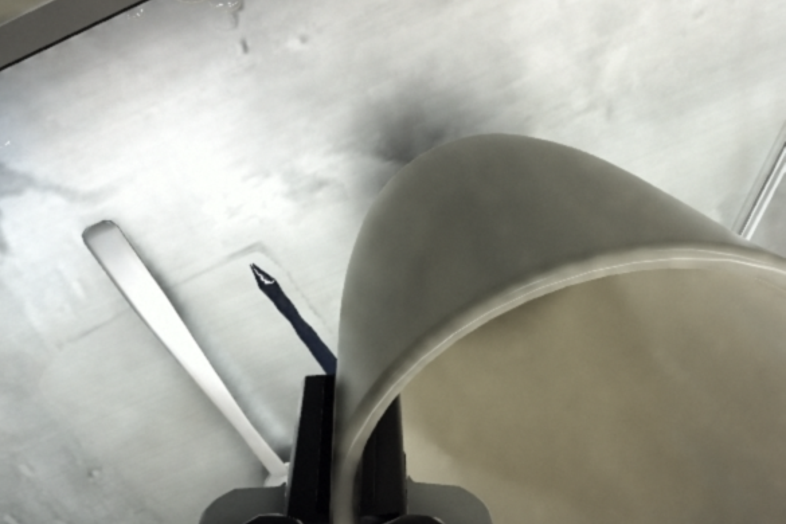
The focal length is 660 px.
What distance is the spoon from the camera at? The camera is separated from the spoon by 20.8 centimeters.
The spoon is on the left or the right of the end effector? The side of the gripper that the spoon is on is the left.
